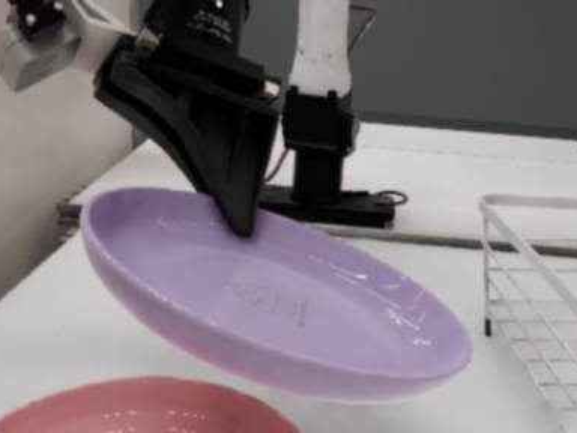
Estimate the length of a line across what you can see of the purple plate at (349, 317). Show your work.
Real span ~ 16.8 cm
Opposite edges: (79, 224), (458, 375)
Span in the image = sqrt((458 - 79)**2 + (375 - 224)**2) = 408 px
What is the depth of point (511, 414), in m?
0.459
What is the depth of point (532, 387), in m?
0.493
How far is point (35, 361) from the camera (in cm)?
47.2
